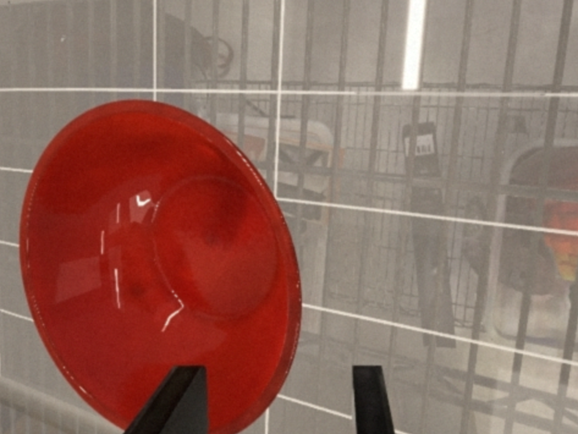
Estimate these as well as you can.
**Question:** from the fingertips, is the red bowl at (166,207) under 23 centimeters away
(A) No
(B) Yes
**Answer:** (B)

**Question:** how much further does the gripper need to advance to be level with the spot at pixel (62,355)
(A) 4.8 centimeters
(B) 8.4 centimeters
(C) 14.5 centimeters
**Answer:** (B)

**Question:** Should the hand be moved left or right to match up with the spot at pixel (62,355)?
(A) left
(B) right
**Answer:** (A)

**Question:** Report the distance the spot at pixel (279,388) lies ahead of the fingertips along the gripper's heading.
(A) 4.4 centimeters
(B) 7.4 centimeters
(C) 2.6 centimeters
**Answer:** (A)

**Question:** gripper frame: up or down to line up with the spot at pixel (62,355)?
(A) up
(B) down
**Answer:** (B)

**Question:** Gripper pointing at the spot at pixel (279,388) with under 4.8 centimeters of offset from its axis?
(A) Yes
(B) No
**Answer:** (A)

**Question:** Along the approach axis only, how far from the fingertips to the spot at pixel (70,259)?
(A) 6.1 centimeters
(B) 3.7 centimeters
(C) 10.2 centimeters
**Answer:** (C)

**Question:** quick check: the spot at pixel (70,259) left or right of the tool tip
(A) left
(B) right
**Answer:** (A)

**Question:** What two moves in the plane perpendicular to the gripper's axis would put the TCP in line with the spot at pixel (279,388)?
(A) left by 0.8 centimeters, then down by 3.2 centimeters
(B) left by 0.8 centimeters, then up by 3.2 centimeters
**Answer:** (A)

